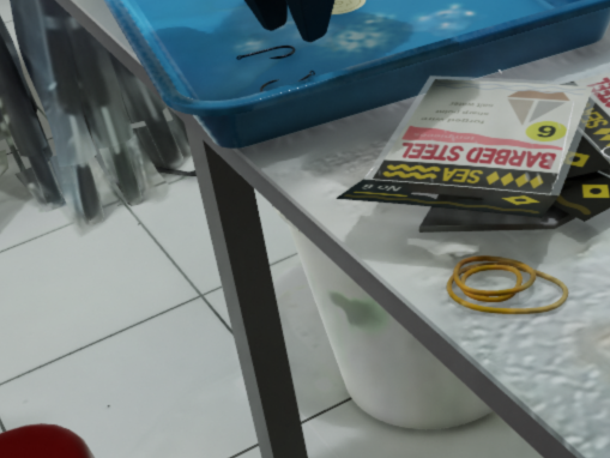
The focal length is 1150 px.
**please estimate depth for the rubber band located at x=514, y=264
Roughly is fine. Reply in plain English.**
The distance between the lens and the rubber band located at x=514, y=264 is 0.4 meters.

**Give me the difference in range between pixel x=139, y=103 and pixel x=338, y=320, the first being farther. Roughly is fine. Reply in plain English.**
The additional distance from the camera to pixel x=139, y=103, beyond pixel x=338, y=320, is 0.6 meters.

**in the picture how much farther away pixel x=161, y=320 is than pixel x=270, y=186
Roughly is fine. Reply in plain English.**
The depth of pixel x=161, y=320 exceeds that of pixel x=270, y=186 by 1.2 meters.

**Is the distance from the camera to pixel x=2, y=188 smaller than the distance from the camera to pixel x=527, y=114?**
no

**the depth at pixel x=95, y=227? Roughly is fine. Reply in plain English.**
The picture puts pixel x=95, y=227 at a depth of 1.9 meters.

